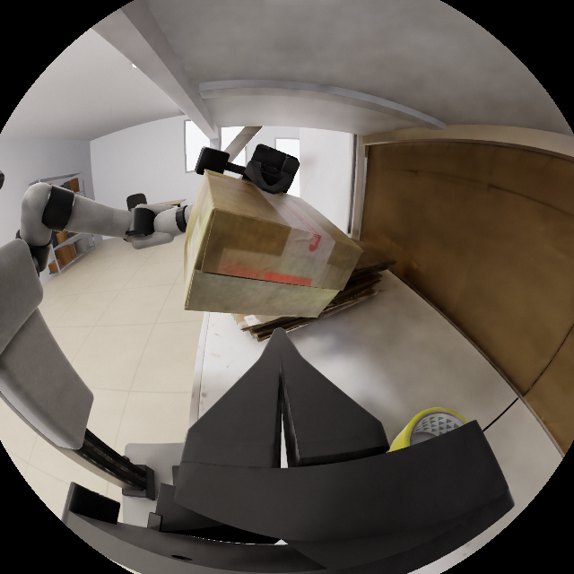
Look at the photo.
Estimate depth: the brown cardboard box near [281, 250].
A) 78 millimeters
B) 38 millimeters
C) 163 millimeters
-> C
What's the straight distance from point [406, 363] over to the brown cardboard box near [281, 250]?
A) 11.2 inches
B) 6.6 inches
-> A
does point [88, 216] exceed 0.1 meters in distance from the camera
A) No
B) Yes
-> B
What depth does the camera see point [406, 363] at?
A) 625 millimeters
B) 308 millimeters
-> B
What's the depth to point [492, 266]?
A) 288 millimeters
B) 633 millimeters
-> A
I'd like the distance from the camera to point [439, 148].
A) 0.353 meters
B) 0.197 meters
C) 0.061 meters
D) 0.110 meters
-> A
